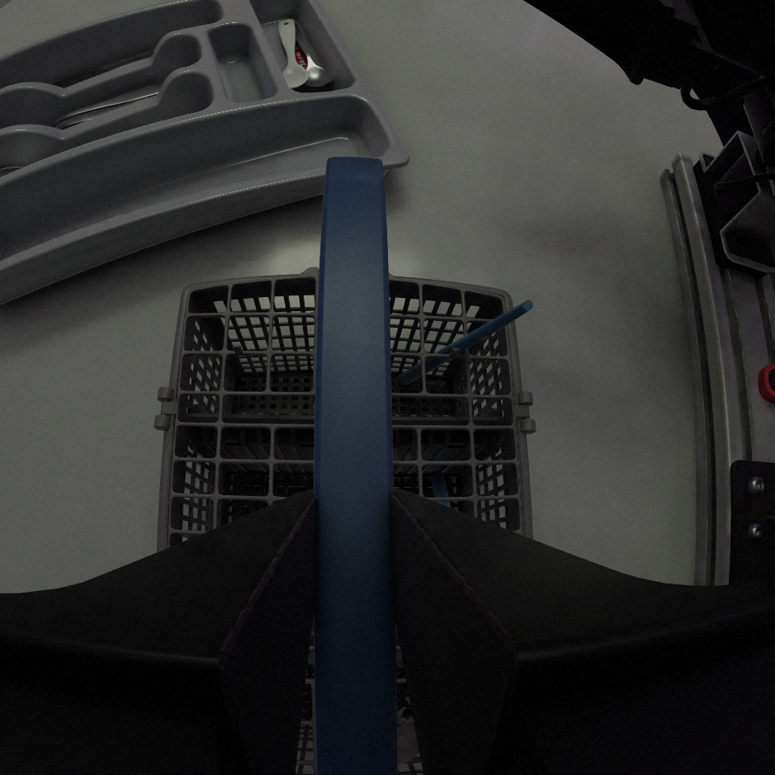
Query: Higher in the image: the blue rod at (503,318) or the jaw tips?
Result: the blue rod at (503,318)
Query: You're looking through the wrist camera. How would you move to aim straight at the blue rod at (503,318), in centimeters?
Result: right 5.1 cm and up 3.9 cm
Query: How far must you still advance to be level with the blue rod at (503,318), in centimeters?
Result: 5.7 cm
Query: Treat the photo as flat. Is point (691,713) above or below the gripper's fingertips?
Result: below
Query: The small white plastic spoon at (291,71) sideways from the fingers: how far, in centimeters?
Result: left 4.7 cm
